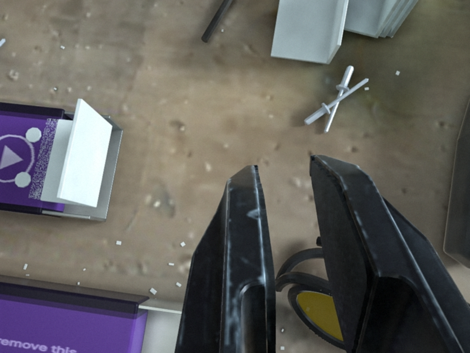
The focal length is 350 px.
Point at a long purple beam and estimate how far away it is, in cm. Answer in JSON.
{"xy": [63, 161], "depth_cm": 17.5}
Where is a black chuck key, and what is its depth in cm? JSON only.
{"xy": [210, 26], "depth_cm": 20.5}
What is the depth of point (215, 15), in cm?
20.7
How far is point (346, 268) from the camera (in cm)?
6.7
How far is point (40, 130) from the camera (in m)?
0.178
